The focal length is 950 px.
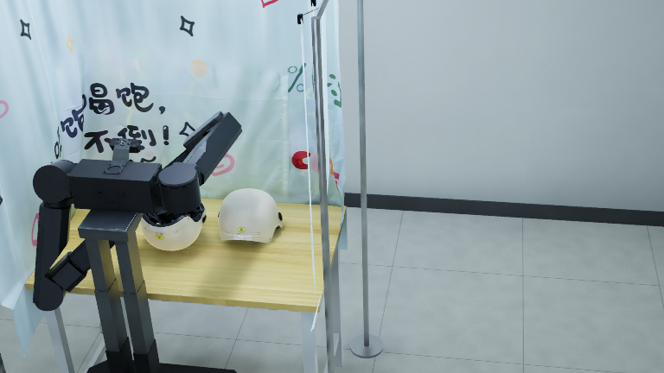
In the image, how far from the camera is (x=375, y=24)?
4358 millimetres

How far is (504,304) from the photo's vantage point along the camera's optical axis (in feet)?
13.693

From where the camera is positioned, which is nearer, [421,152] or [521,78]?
[521,78]

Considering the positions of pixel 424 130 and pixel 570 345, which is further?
pixel 424 130

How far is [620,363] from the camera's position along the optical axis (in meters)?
3.829

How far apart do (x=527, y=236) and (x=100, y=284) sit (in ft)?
7.744

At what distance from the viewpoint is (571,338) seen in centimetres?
396.9

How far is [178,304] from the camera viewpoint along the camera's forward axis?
13.948ft

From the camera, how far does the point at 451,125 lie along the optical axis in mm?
4563

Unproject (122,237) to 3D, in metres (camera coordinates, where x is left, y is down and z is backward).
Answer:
(0.625, 0.153, -2.826)

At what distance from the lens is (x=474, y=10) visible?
4.246 m

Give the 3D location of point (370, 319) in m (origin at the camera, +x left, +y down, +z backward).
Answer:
(-0.167, 0.579, -4.114)

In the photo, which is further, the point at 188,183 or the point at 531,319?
the point at 531,319

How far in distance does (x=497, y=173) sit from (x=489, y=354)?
108.3 cm

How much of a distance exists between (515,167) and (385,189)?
0.663 m

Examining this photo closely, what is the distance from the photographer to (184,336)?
4.062 m

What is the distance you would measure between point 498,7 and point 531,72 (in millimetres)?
350
